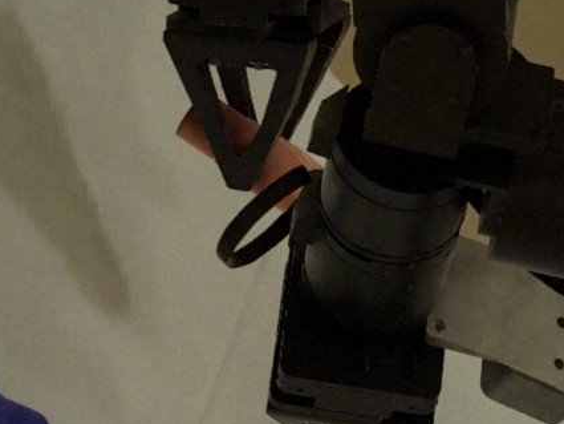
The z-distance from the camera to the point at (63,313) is one hundred forty-three centimetres.
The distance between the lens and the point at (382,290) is one hundred twenty centimetres.
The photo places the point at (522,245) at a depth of one hundred sixteen centimetres.
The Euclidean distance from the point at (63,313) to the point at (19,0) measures eighteen centimetres.
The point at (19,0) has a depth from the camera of one hundred fifty-two centimetres.
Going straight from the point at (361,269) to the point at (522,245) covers seven centimetres.
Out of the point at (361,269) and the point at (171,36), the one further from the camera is the point at (171,36).
